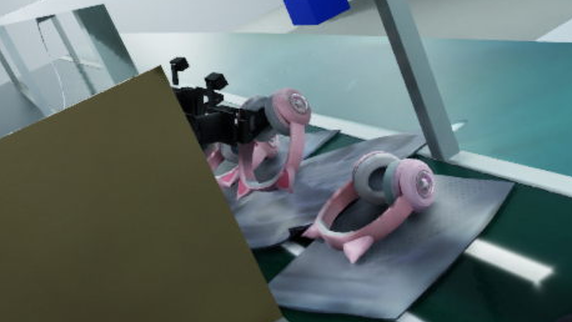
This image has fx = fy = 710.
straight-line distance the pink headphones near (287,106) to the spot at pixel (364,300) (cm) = 46
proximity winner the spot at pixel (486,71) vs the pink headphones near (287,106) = pink headphones near (287,106)
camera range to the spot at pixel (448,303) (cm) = 89
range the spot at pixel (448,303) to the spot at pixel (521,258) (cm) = 12
